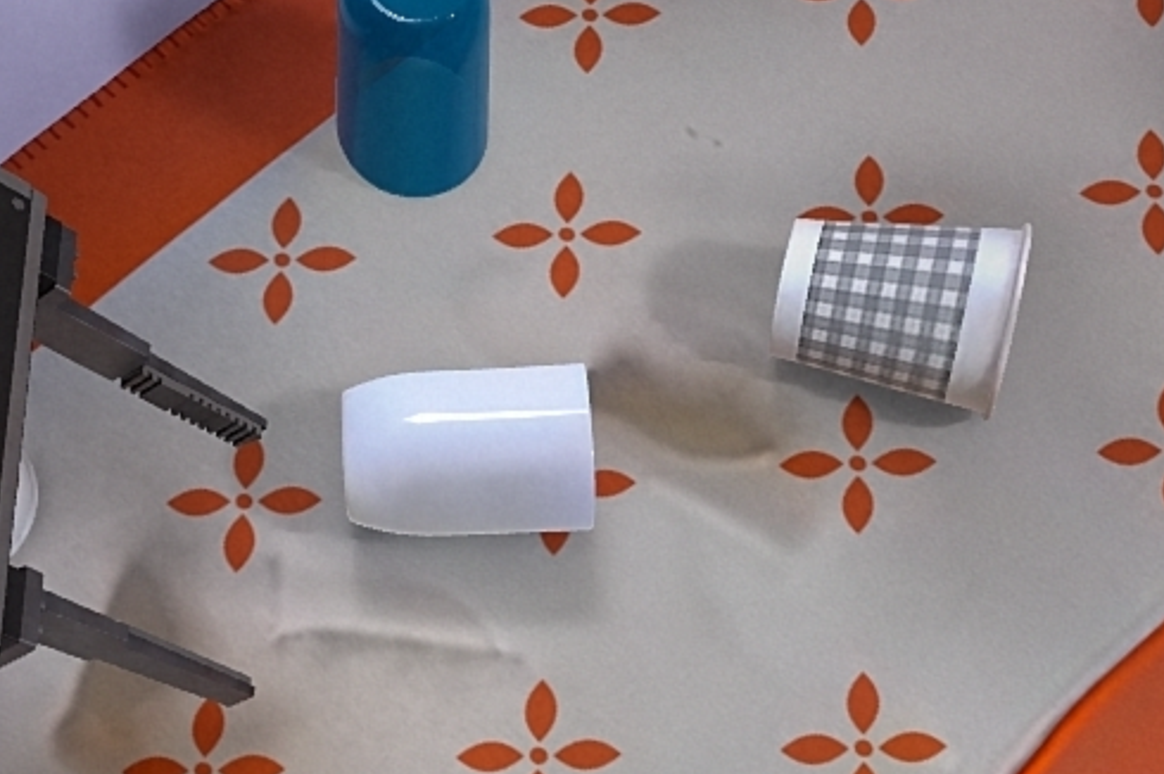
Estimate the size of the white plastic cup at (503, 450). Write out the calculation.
Physical size: about 9.1 cm
Edge pixels: (342, 459), (593, 446)
Size in the image = sqrt((593 - 342)^2 + (459 - 446)^2) = 251 px
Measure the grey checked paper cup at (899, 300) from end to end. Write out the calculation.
Physical size: about 8.6 cm
Edge pixels: (782, 276), (1013, 323)
Size in the image = sqrt((1013 - 782)^2 + (323 - 276)^2) = 236 px
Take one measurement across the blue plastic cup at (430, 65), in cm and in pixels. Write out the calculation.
Physical size: about 6.0 cm
Edge pixels: (337, 64), (489, 67)
Size in the image = sqrt((489 - 337)^2 + (67 - 64)^2) = 152 px
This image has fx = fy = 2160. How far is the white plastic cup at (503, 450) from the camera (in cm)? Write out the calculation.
Distance = focal length * physical size / size in the image = 2160 * 9.1 / 251 = 78.3 cm
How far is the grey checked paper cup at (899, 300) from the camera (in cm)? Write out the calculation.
Distance = focal length * physical size / size in the image = 2160 * 8.6 / 236 = 78.7 cm
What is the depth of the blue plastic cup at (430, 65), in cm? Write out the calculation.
Distance = focal length * physical size / size in the image = 2160 * 6.0 / 152 = 85.3 cm
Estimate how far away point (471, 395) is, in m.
0.796
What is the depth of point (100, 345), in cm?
70.2
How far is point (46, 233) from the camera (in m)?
0.680
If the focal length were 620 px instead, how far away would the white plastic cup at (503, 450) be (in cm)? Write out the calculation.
Distance = focal length * physical size / size in the image = 620 * 9.1 / 251 = 22.5 cm
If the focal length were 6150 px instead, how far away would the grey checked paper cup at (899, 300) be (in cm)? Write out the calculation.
Distance = focal length * physical size / size in the image = 6150 * 8.6 / 236 = 224.1 cm
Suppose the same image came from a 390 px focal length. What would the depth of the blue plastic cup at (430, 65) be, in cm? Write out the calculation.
Distance = focal length * physical size / size in the image = 390 * 6.0 / 152 = 15.4 cm
